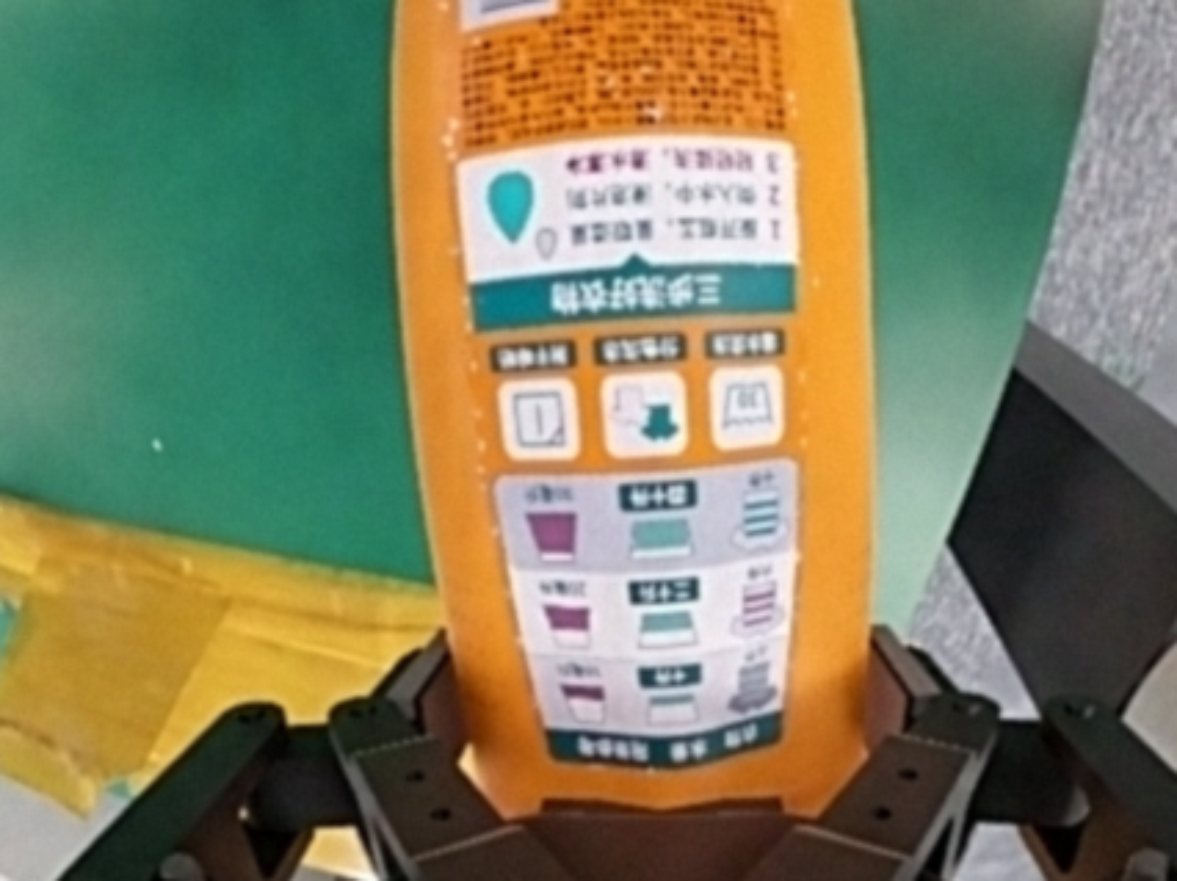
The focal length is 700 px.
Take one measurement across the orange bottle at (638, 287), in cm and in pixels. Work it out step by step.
Actual span ≈ 7.7 cm
Endpoints: (400, 295), (870, 280)
Apparent span = √((870 − 400)² + (295 − 280)²) = 470 px
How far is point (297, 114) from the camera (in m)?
0.218
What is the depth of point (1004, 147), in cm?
23.1
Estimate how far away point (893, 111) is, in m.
0.226
